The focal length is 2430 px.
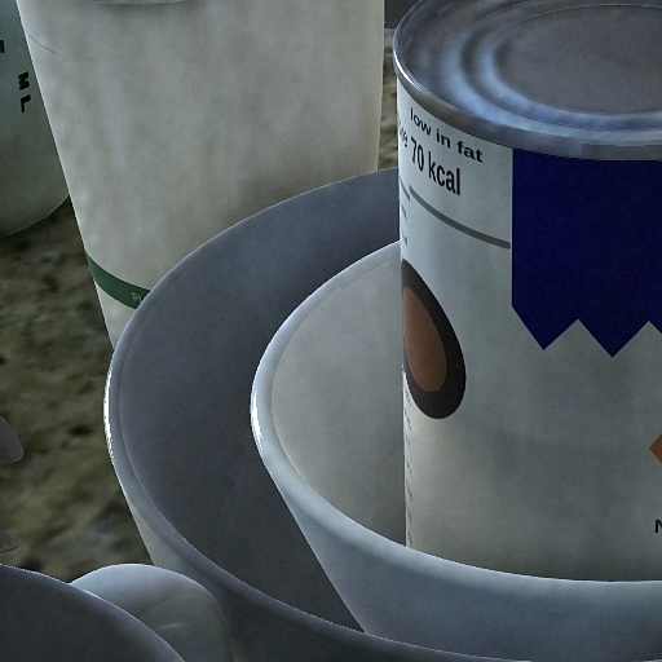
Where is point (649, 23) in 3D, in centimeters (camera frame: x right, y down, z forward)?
(5.4, -5.2, 41.1)

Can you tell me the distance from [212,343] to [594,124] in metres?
0.126

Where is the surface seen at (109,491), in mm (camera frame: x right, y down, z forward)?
(-48, 35, 529)

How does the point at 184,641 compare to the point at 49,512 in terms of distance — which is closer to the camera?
the point at 184,641

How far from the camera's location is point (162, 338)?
46.6 centimetres

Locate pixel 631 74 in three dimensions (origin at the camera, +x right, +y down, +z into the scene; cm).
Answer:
(4.9, -4.2, 39.5)

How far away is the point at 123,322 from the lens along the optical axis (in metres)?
0.559

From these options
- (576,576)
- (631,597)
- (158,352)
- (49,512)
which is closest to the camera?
(631,597)

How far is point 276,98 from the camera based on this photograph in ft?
1.683

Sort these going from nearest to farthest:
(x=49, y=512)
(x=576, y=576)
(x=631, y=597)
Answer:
(x=631, y=597) → (x=576, y=576) → (x=49, y=512)

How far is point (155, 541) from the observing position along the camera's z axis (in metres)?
0.406

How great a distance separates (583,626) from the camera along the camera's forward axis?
38.5 cm

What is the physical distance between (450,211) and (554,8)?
51mm

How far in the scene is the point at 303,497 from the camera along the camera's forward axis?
0.407 metres

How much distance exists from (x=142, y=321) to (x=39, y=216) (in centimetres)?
17.9

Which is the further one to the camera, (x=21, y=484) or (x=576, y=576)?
(x=21, y=484)

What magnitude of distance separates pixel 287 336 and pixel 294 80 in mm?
83

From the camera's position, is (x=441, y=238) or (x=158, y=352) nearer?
(x=441, y=238)

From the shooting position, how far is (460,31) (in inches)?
16.18

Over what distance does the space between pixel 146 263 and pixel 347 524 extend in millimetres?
154

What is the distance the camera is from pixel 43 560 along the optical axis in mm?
510

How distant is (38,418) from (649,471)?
0.650ft

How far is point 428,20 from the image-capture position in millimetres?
414
